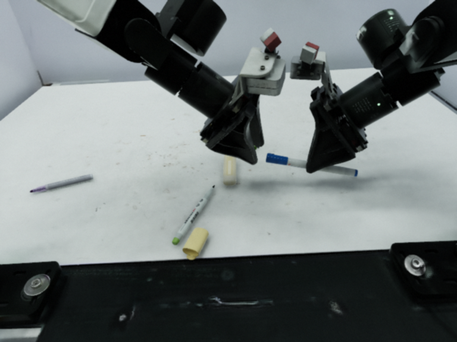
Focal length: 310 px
A ruler laid along the yellow pen cap located at (192, 248) would read about 4.6 cm.
Weighing the highlighter pen located at (228, 159) against the white pen located at (180, 236) for camera distance, the nearer is the white pen.
The true width of the yellow pen cap located at (192, 248) is 2.4 cm.
The segment joining the grey pen located at (40, 188) and the yellow pen cap located at (192, 248) has a length of 32.4 cm.
The image puts the grey pen located at (40, 188) at a depth of 55.0 cm.
In camera coordinates, the yellow pen cap located at (192, 248) has a depth of 41.2 cm.
